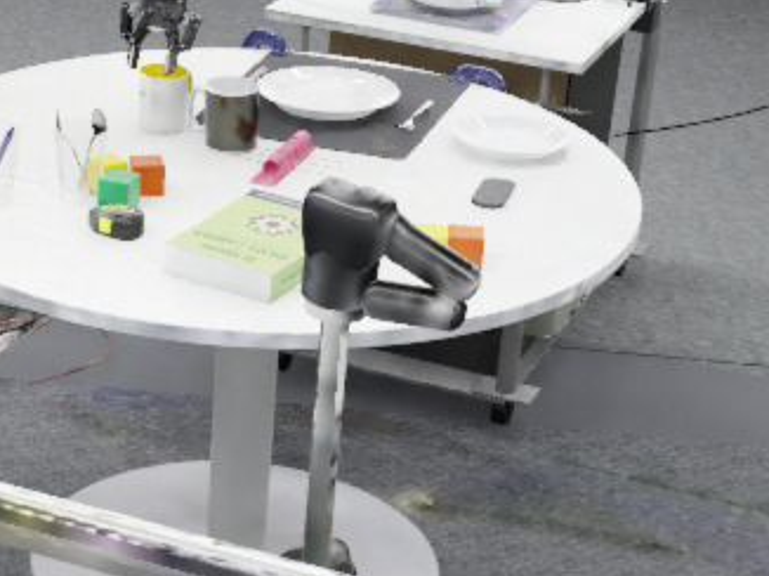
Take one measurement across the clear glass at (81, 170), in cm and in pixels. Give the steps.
Physical span ≈ 13.6 cm
Endpoints: (81, 118), (81, 207)
Apparent span = 207 − 118 = 89 px
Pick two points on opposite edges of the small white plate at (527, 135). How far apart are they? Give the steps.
Physical span ≈ 18.6 cm
Endpoints: (455, 135), (570, 135)
Apparent span = 570 − 455 = 115 px
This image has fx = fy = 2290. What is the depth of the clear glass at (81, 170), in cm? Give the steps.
Distance from the camera = focal length × physical span ÷ apparent span = 2290 × 13.6 ÷ 89 = 349.9 cm
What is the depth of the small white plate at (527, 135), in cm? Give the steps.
Distance from the camera = focal length × physical span ÷ apparent span = 2290 × 18.6 ÷ 115 = 370.4 cm
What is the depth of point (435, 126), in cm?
378.1
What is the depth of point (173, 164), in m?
3.608
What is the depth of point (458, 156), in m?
3.658
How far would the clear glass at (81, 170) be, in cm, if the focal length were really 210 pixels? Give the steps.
Distance from the camera = focal length × physical span ÷ apparent span = 210 × 13.6 ÷ 89 = 32.1 cm
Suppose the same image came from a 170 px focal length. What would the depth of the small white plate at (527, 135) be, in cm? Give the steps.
Distance from the camera = focal length × physical span ÷ apparent span = 170 × 18.6 ÷ 115 = 27.5 cm
